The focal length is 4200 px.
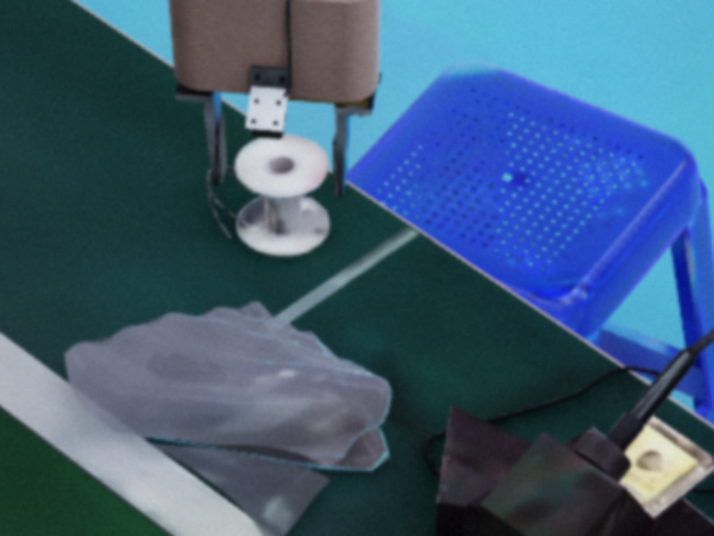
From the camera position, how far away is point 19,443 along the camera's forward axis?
9.760 feet

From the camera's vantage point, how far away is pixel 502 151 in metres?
3.706

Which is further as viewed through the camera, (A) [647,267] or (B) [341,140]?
(A) [647,267]

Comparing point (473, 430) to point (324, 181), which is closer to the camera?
point (473, 430)

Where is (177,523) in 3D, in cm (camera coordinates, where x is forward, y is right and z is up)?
(291.1, -12.4, -17.7)

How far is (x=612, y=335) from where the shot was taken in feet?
13.001

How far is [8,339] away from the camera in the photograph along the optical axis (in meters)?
3.047

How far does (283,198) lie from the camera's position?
3.078 m

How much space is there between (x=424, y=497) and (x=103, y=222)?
37.3 centimetres

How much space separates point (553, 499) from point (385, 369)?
13.32 inches

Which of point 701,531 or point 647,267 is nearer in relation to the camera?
point 701,531

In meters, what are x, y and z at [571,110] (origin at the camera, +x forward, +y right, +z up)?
(3.747, 0.192, 0.140)

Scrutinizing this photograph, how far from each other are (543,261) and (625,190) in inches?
4.62

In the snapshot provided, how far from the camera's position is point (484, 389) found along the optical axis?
3.015 metres

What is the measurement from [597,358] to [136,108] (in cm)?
44.3

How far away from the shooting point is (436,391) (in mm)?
3014

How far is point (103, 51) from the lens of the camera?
3296 mm

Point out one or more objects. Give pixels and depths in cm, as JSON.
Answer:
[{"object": "translucent bag", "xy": [264, 360], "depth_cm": 297.8}, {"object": "black soldering iron", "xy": [644, 412], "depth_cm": 275.6}, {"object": "white solder spool", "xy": [289, 175], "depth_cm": 309.3}, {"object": "soldering iron stand", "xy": [564, 522], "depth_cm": 270.9}]
